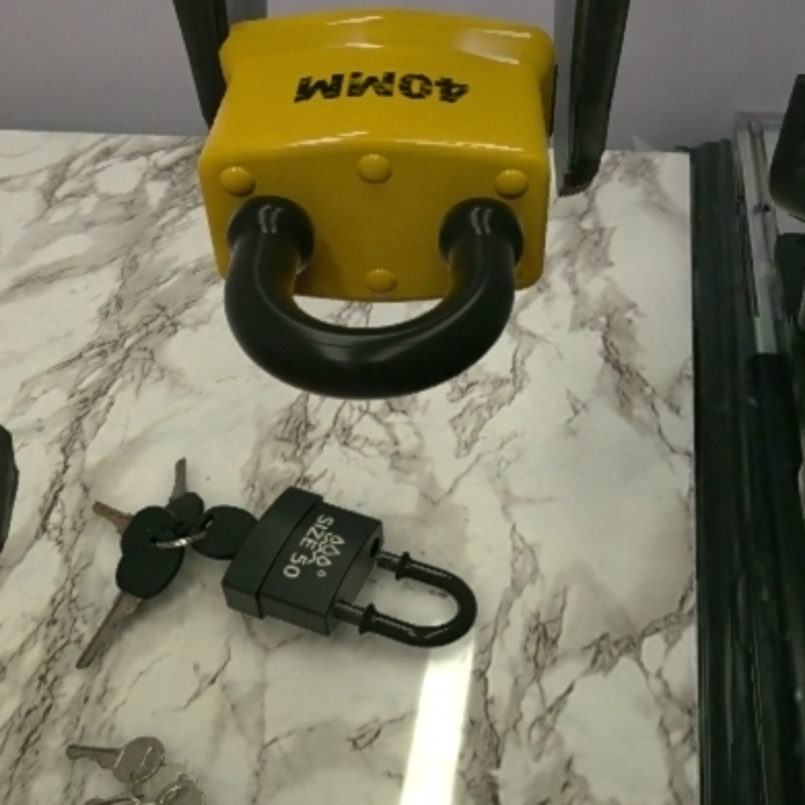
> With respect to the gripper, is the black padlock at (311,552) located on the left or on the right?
Left.
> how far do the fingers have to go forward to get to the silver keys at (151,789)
3.1 in.
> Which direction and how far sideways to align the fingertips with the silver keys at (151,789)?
Left: 4.4 in.
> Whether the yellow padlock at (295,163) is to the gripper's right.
No.
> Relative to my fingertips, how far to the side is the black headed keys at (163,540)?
Left: 5.2 in.
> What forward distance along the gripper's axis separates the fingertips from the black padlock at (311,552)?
6.4 in.
